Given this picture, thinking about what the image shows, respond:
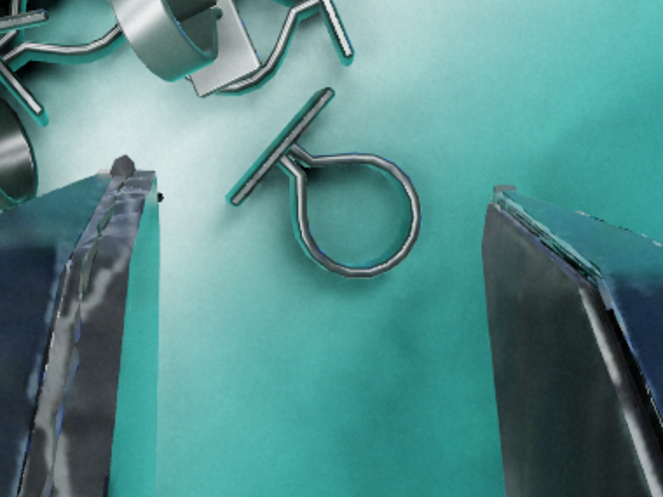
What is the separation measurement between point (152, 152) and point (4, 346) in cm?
6.0

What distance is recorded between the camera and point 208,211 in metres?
0.124

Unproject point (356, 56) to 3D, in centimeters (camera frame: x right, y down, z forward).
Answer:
(0.3, -2.0, 12.5)

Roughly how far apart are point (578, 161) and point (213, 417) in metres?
0.046

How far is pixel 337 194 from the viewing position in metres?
0.125

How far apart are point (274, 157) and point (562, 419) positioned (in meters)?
0.047

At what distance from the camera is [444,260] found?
126mm

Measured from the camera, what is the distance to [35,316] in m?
0.068

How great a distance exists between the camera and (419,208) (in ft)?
0.396

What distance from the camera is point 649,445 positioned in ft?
0.214

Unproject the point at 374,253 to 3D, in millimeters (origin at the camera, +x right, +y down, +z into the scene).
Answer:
(4, 0, 126)

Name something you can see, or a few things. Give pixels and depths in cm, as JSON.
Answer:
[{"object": "black ring clip", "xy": [280, 147], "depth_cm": 11.7}]

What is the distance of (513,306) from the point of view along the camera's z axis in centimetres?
9.3

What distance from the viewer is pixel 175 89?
12.4cm
